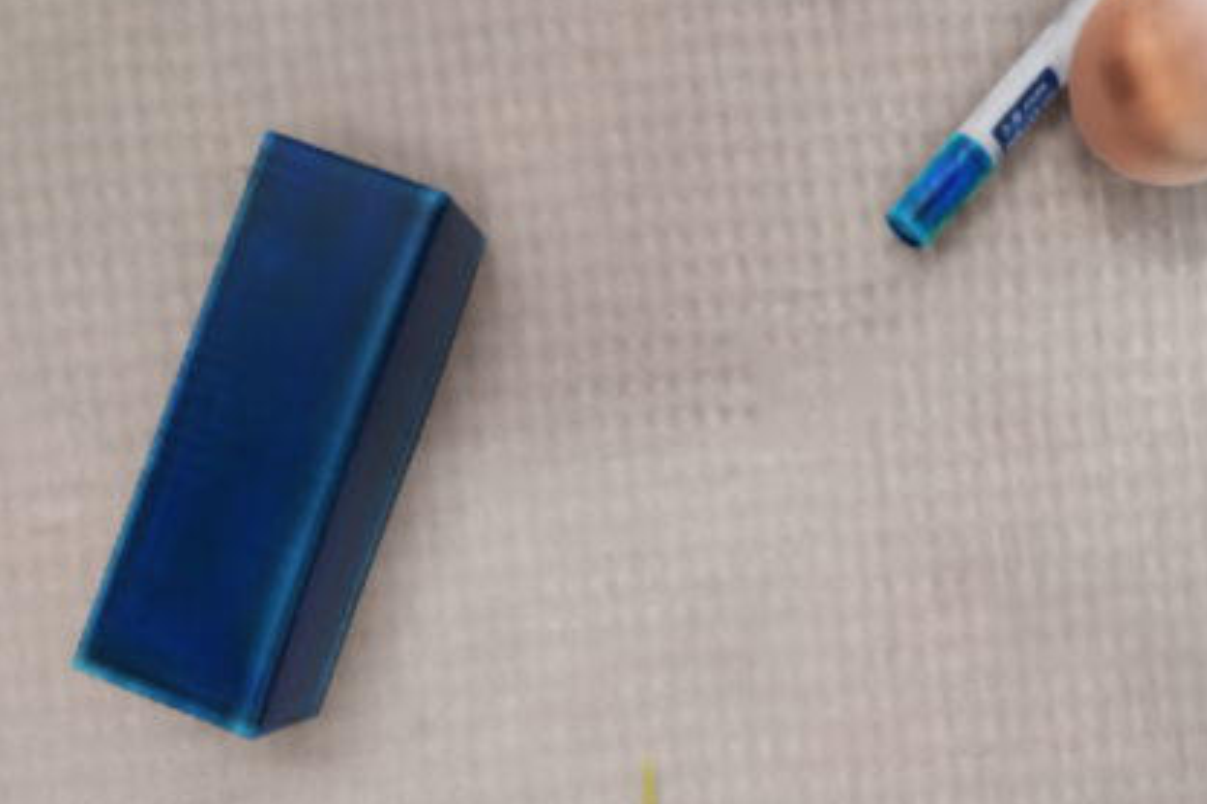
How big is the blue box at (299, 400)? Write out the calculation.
True size ≈ 15.4 cm
Opposite edges: (186, 713), (383, 171)
Size in the image = √((383 − 186)² + (713 − 171)²) = 577 px
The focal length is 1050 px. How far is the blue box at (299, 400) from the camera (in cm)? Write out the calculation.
Distance from the camera = focal length × true size / size in the image = 1050 × 15.4 / 577 = 28.0 cm
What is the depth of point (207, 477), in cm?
28.0
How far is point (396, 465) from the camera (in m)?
0.310
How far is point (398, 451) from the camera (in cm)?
30.8
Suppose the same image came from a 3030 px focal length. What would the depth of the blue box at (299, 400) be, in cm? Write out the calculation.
Distance from the camera = focal length × true size / size in the image = 3030 × 15.4 / 577 = 80.9 cm
